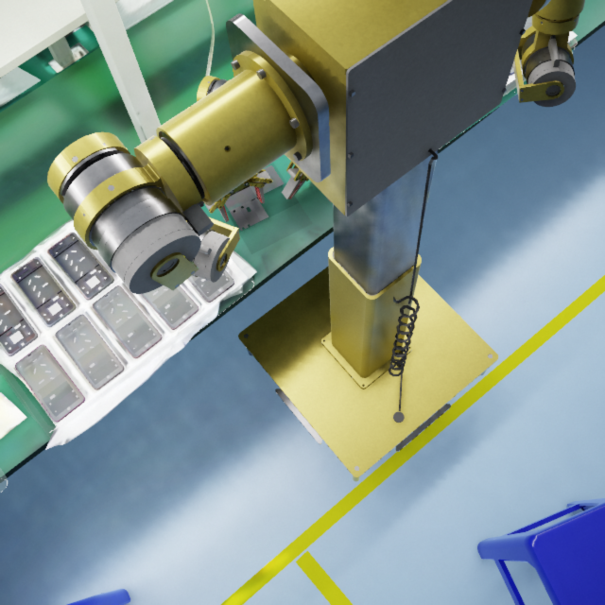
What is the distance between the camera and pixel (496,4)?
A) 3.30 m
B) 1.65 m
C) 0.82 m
C

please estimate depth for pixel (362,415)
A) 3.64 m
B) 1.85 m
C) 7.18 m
B

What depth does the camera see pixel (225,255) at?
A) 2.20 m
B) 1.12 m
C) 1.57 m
B

